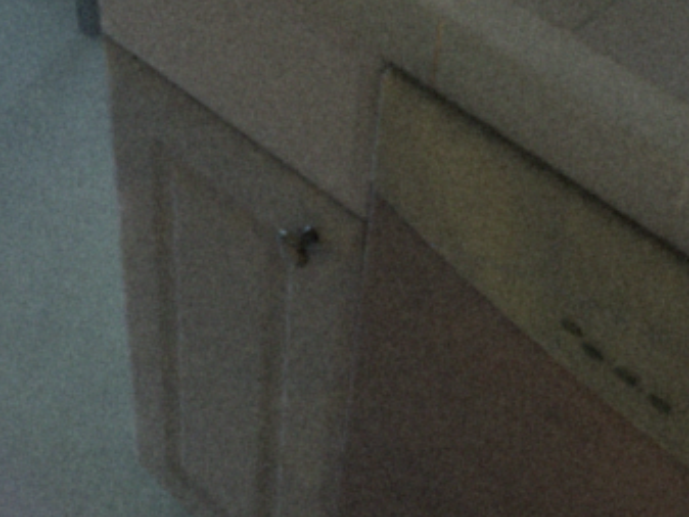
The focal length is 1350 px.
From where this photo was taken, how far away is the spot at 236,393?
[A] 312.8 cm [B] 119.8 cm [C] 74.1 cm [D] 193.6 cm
[B]

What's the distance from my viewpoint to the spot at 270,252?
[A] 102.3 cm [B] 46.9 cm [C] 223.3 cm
[A]

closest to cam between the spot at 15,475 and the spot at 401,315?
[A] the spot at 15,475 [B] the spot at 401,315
[B]

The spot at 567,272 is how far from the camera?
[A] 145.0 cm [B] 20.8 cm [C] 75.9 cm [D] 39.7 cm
[C]

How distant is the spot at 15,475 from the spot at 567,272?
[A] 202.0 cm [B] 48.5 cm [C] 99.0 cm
[C]

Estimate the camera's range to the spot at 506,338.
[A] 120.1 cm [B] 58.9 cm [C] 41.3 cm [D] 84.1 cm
[D]

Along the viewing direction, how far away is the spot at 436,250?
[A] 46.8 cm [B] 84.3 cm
[B]

